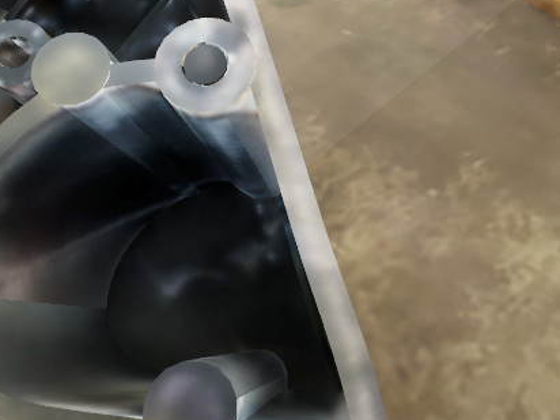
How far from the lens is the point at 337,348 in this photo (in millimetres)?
94

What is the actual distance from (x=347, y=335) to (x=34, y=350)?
0.071 meters

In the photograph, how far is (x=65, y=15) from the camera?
0.204m

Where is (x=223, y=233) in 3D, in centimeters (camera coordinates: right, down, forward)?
(-1.6, 0.7, 17.2)

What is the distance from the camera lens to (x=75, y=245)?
148 millimetres

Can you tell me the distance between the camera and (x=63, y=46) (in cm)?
11.5

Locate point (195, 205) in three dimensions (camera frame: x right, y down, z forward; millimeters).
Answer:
(-25, -1, 177)

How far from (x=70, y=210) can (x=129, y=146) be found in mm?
22

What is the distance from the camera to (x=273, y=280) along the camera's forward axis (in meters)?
0.165

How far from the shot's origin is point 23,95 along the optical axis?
0.513 ft

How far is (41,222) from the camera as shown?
132mm

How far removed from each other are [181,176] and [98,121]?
0.147ft

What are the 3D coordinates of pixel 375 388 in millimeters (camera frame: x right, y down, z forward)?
(17, 30, 92)

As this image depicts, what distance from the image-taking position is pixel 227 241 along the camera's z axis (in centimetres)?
17.1

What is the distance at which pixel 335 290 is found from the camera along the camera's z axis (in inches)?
3.80
